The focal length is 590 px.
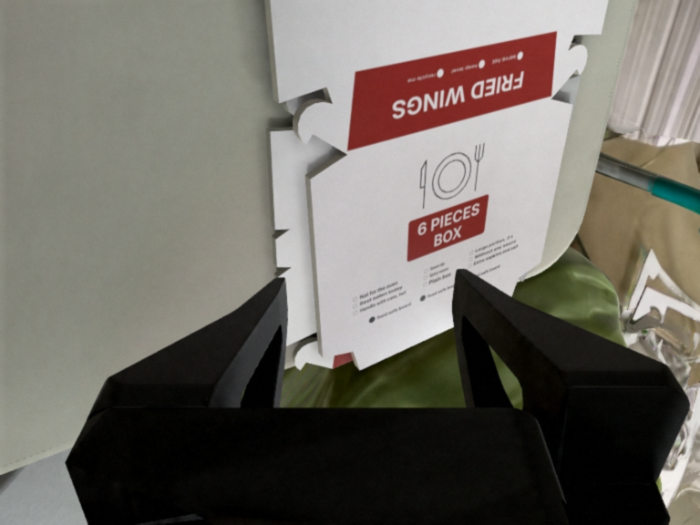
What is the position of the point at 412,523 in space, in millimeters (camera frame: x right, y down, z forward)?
(8, 34, 76)

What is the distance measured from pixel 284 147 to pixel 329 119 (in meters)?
0.03

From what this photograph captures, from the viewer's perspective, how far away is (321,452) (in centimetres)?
8.6

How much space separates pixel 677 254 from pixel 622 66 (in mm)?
417

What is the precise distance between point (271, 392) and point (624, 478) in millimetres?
83

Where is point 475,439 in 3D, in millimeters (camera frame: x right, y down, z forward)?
(18, 26, 85)

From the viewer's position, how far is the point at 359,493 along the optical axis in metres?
0.08

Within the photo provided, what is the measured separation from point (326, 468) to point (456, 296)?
8.9 cm

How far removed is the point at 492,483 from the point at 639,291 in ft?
3.54

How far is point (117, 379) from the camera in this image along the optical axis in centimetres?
9.6

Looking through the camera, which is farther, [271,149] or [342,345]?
[342,345]

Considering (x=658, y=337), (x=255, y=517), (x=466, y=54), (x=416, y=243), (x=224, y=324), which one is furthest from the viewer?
(x=658, y=337)

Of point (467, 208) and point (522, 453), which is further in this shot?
point (467, 208)

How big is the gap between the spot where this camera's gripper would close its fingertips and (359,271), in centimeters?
19.5

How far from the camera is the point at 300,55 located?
275 mm

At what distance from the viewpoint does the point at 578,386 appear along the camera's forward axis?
0.293ft

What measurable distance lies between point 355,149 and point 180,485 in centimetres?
25.4

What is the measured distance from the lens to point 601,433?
95mm

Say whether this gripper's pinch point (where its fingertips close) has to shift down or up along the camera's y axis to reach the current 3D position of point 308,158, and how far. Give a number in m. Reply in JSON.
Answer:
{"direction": "up", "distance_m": 0.064}

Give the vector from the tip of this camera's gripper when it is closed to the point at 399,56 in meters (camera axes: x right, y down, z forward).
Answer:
(0.020, -0.116, 0.135)

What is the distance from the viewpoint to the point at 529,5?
33.6cm

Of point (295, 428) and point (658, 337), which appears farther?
point (658, 337)

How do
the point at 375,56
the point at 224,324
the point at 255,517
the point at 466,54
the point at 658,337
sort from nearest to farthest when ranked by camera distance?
1. the point at 255,517
2. the point at 224,324
3. the point at 375,56
4. the point at 466,54
5. the point at 658,337

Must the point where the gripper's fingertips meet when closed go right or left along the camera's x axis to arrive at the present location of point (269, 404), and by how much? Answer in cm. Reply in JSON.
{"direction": "left", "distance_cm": 2.6}

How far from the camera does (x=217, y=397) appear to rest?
95 millimetres

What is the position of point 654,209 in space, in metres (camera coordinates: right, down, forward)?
(0.620, -0.108, 1.192)

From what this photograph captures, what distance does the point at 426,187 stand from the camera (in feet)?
1.18
